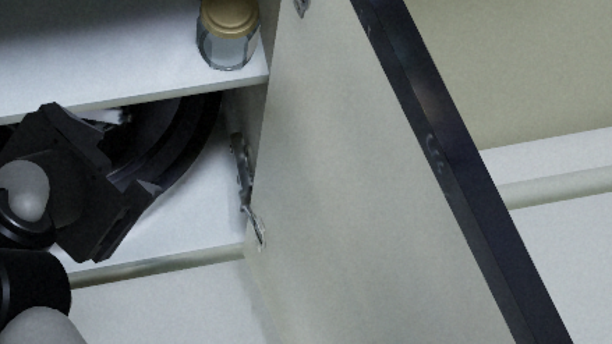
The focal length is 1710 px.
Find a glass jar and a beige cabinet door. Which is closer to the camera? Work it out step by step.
Glass jar: at (227, 50), depth ~ 139.0 cm
Beige cabinet door: at (441, 266), depth ~ 111.2 cm
Comparison: 111.2 < 139.0
Closer to the camera: beige cabinet door
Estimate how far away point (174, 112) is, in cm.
166.1
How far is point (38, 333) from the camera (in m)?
1.059
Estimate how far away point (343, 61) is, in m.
1.161
